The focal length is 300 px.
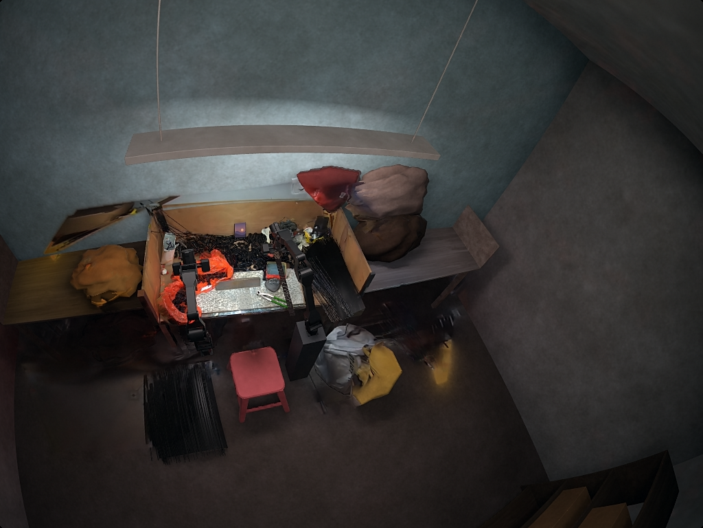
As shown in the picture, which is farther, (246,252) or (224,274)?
(246,252)

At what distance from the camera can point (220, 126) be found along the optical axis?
36.78 inches

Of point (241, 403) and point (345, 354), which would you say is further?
point (345, 354)

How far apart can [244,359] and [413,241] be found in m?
1.35

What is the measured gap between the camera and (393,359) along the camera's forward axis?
2033 mm

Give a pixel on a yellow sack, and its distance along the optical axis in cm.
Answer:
(377,387), 195.6 cm

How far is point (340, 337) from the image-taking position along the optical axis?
2.08 metres

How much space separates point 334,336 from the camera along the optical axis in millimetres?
2045

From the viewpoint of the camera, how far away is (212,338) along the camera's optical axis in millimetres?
1934

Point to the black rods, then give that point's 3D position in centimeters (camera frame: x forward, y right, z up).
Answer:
[189,416], at (165.5, -109.0, -102.5)

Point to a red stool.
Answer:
(257, 380)

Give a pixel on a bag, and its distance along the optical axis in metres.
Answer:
(104, 282), 1.308 metres

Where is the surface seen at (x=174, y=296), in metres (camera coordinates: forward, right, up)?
(1.486, -0.990, -0.183)

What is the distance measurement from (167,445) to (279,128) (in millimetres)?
2079

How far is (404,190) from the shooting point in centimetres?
181.0

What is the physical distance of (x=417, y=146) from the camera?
1230 mm

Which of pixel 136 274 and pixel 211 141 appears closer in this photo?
pixel 211 141

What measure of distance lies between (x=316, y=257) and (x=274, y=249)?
1.151ft

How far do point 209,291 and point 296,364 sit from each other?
715 millimetres

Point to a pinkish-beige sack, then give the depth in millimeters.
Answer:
(393, 186), 1775 millimeters

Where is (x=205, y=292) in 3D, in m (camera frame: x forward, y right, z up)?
(1.592, -0.838, -0.164)

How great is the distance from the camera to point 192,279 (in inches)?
44.89
